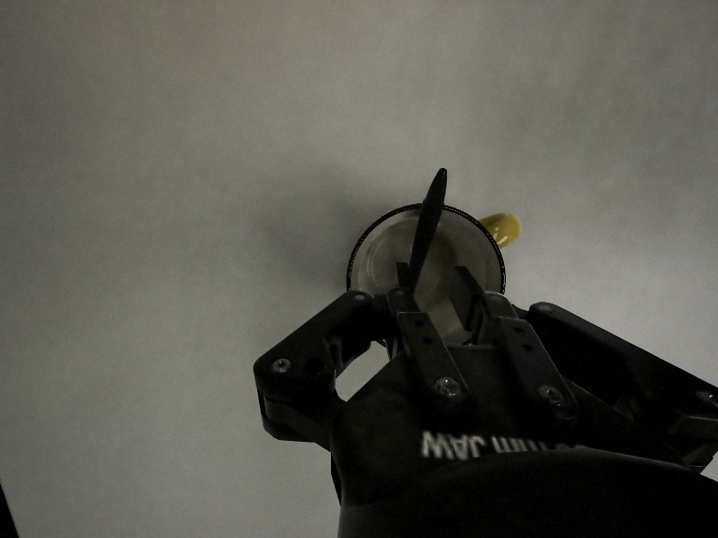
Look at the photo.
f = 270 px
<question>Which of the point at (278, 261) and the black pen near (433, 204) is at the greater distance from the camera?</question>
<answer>The point at (278, 261)</answer>
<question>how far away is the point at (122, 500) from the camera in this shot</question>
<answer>11.9 inches</answer>
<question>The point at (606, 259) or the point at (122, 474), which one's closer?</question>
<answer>The point at (606, 259)</answer>
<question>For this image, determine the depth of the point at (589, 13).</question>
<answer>8.5 inches</answer>
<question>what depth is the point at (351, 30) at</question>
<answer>8.9 inches</answer>
